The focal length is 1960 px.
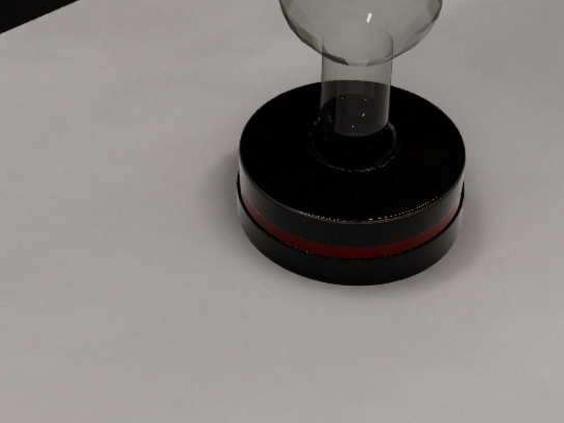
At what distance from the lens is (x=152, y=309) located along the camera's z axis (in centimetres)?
43.5

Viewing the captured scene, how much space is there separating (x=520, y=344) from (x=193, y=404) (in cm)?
7.5

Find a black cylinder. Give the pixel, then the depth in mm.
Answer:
[428, 254], 447 mm

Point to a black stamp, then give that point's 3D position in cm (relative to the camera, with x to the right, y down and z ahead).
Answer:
(319,150), at (0.9, -1.4, 44.5)

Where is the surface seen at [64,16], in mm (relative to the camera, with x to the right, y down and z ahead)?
(-57, -51, 517)

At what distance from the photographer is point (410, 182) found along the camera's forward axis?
442mm

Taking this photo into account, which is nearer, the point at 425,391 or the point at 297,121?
the point at 425,391

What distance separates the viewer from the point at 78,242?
45.1cm

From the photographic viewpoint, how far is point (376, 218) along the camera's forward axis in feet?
1.422

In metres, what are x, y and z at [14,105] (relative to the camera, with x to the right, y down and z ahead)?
(-0.066, -0.026, 0.487)

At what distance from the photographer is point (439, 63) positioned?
51.0 cm

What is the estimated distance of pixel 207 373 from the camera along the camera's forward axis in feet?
1.382

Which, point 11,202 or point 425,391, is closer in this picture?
point 425,391

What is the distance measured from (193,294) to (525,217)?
84 mm

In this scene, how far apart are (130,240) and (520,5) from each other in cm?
14.1

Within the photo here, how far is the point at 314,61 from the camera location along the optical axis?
19.99 inches

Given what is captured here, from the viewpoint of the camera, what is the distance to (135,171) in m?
0.471

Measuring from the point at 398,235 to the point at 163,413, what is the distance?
0.068 metres
